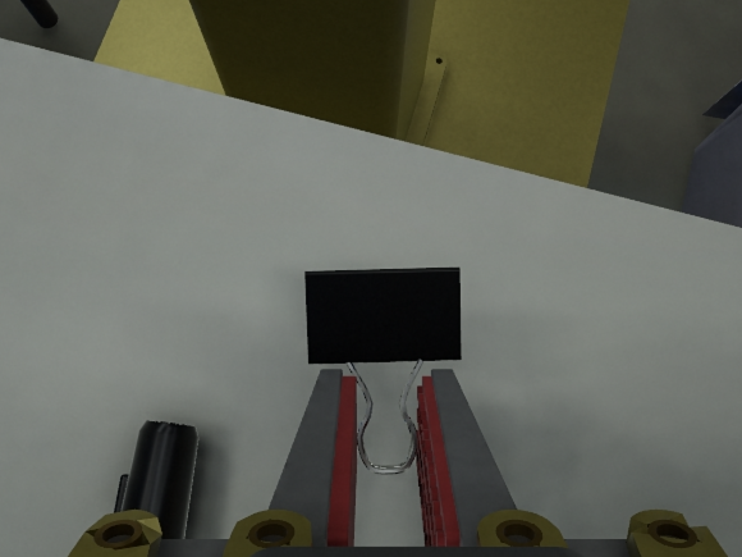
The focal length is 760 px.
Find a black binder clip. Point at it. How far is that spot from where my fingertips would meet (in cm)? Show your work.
Where the fingertips would meet: at (386, 426), depth: about 16.1 cm
Black binder clip: at (346, 319), depth: about 16.7 cm
Ahead = object depth - fingertip depth = 16.7 - 16.1 = 0.6 cm
Right of the fingertips: about -0.9 cm
Down from the fingertips: about -2.2 cm
Straight-line distance = sqrt(ahead^2 + right^2 + down^2) = sqrt(0.6^2 + (-0.9)^2 + (-2.2)^2) = 2.5 cm
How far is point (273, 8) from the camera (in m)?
0.444
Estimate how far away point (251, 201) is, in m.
0.243
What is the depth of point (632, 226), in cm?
24.2
